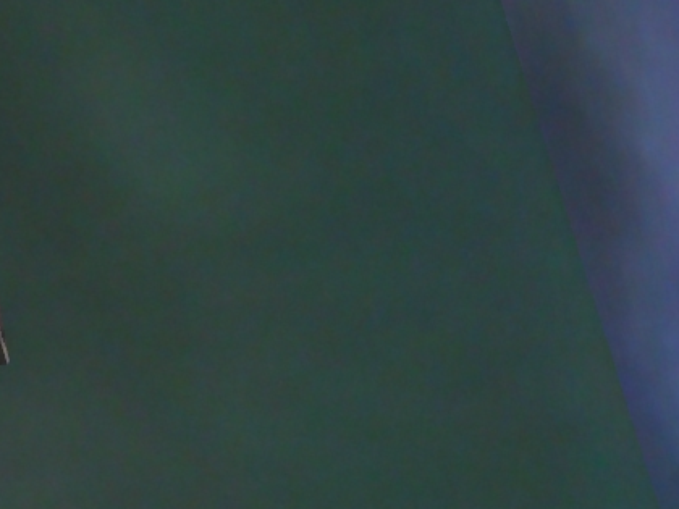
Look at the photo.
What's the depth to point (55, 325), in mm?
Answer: 147 mm
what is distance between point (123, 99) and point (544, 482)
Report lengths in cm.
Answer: 9.0 cm
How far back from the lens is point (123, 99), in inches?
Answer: 5.0 in
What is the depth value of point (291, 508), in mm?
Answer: 167 mm
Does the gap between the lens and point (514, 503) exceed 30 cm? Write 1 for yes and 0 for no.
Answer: 0
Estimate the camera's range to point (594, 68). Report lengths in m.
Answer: 0.122 m
